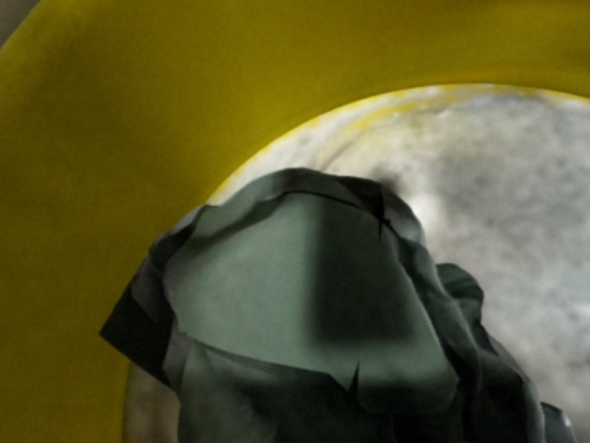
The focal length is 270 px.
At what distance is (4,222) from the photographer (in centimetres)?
10.3

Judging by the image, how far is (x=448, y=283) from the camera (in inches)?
3.65

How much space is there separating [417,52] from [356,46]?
0.026m

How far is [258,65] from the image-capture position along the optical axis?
0.119 metres

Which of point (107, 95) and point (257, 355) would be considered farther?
point (107, 95)

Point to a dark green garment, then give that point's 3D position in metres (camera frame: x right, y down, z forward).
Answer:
(392, 352), at (0.018, 0.024, 0.044)

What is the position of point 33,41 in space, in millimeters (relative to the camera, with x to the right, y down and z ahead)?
(-71, -49, 92)

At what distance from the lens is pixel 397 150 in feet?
0.403

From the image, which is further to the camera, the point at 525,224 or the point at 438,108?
the point at 438,108

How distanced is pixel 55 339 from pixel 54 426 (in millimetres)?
34

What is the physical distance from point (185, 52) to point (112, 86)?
0.027 meters

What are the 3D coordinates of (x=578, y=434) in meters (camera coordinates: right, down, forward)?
(0.096, 0.071, 0.072)

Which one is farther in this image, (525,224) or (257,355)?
(525,224)

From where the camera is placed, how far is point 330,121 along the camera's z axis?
13.9 cm

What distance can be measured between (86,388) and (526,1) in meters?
0.227

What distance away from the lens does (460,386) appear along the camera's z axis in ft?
0.199

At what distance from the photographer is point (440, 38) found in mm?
111

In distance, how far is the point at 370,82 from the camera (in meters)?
0.130
